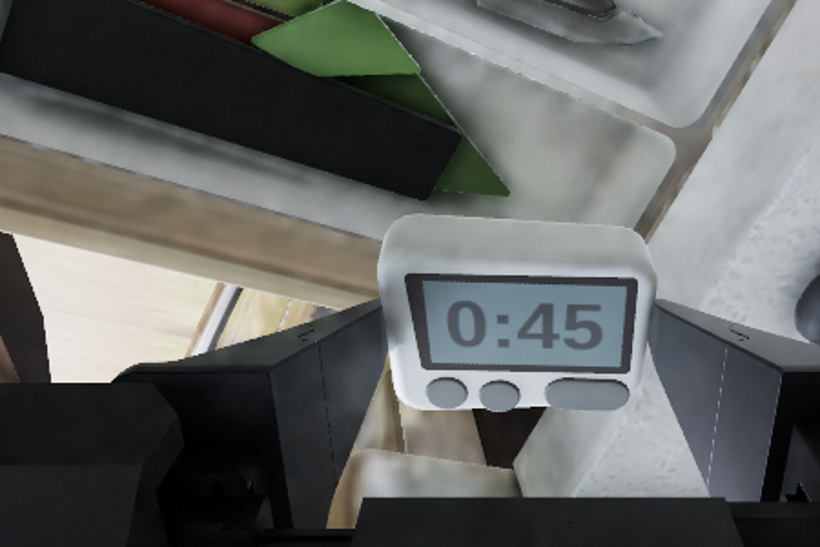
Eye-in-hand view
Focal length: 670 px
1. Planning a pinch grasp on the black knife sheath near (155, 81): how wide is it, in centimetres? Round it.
I'd estimate 4 cm.
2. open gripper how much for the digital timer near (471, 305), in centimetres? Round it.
7 cm wide.
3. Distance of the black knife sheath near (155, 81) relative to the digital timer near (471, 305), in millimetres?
It's about 176 mm.
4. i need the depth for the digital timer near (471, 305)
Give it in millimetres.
Its depth is about 172 mm.
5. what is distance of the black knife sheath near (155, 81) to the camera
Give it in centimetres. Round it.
26 cm.
